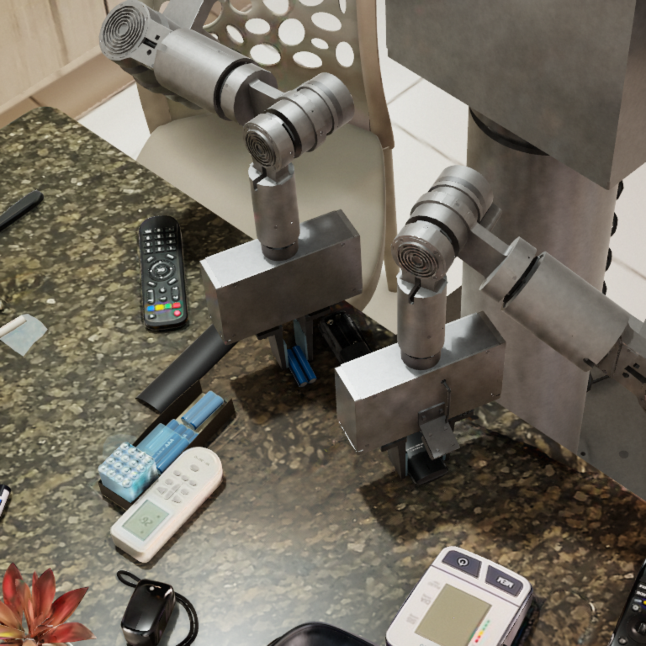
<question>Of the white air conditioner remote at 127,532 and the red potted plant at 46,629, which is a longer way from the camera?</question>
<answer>The white air conditioner remote</answer>
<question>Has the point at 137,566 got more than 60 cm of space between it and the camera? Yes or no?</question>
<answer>Yes</answer>
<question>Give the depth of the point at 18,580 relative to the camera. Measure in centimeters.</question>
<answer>107 cm</answer>
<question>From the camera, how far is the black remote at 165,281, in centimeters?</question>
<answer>148 cm</answer>
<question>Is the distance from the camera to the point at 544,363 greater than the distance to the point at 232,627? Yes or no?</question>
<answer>Yes</answer>
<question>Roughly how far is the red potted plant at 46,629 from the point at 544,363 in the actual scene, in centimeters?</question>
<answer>66 cm</answer>
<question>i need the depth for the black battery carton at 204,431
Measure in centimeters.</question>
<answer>134 cm</answer>
